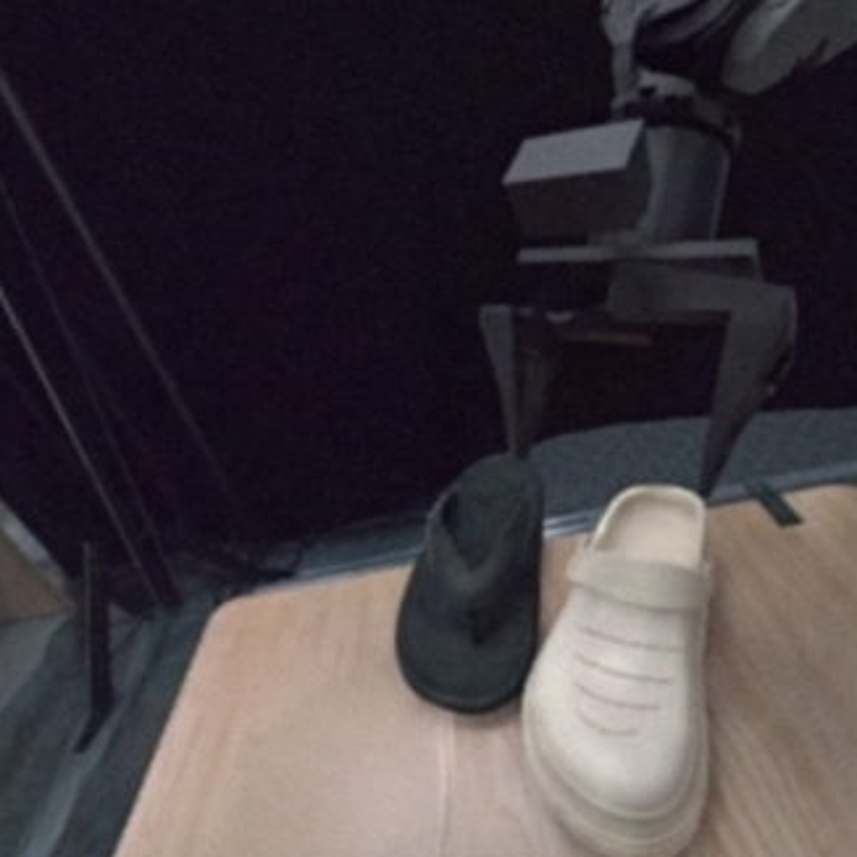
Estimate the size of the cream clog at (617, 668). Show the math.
Real size ≈ 25.5 cm
Opposite edges: (610, 856), (624, 491)
Size in the image = √((624 - 610)² + (856 - 491)²) = 365 px
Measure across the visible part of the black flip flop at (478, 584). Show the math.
Real size ≈ 11.2 cm
Opposite edges: (407, 581), (541, 587)
Size in the image = √((541 - 407)² + (587 - 581)²) = 134 px
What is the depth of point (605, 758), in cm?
26.2
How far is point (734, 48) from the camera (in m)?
0.231
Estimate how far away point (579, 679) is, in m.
0.303
